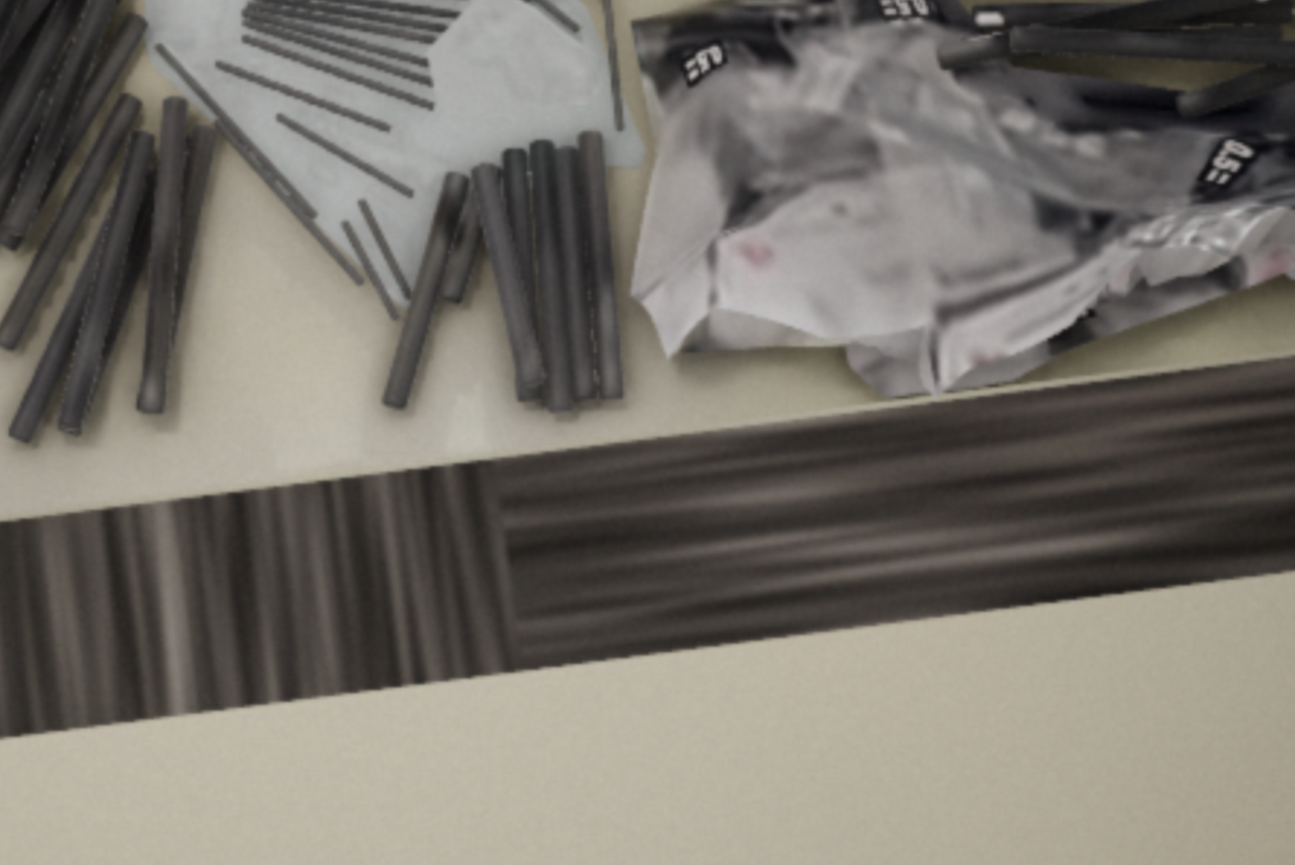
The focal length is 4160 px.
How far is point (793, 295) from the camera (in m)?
1.73
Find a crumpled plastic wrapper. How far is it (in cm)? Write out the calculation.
Location: (795, 260)
Edge pixels: (637, 301), (843, 259)
Apparent size = sqrt((843 - 637)**2 + (301 - 259)**2) = 210 px
Physical size ~ 8.8 cm
Depth = focal length * physical size / apparent size = 4160 * 8.8 / 210 = 174.3 cm
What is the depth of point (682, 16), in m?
1.80
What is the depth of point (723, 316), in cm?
173.3
